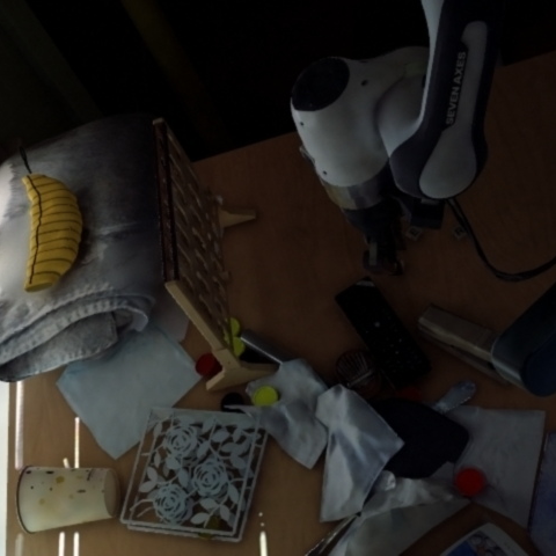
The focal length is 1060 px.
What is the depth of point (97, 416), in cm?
143.4
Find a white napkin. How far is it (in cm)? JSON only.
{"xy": [499, 453], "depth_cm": 124.1}
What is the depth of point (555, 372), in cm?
54.2
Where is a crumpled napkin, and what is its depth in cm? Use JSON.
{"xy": [360, 450], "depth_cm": 126.0}
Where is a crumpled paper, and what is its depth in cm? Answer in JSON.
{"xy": [298, 385], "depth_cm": 133.5}
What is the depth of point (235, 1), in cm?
289.4
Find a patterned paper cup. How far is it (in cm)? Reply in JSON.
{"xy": [49, 492], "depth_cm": 131.1}
